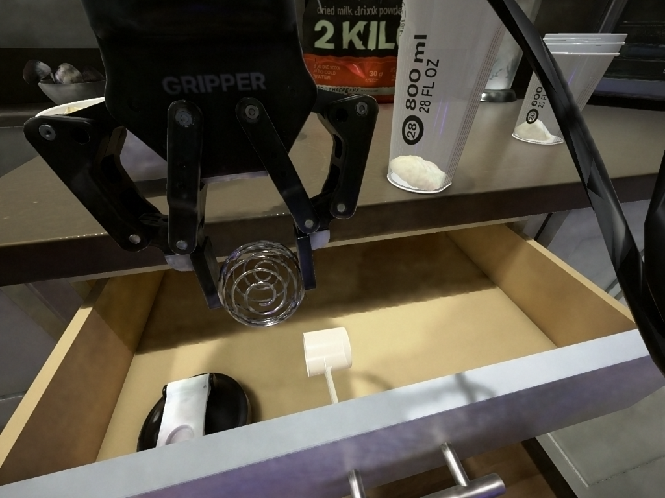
How far is the white scoop at column 336, row 356 from where the picture was taken? Tell me briefly. -> Roughly 283 millimeters from the viewpoint.
Is the tall clear cup at column 447, row 76 or pixel column 187, row 320 the nearer one? Answer in a sentence. -> That's the tall clear cup at column 447, row 76.
Give the depth of pixel column 251, row 137 relative to the camera. Tell me briefly. -> Estimated at 114 millimeters.
What's the distance from my viewpoint to pixel column 190, row 371? Answer in a sentence. -> That's 307 millimeters.
750 millimeters: is pixel column 321, row 285 farther than that from the camera? True or false? -> false
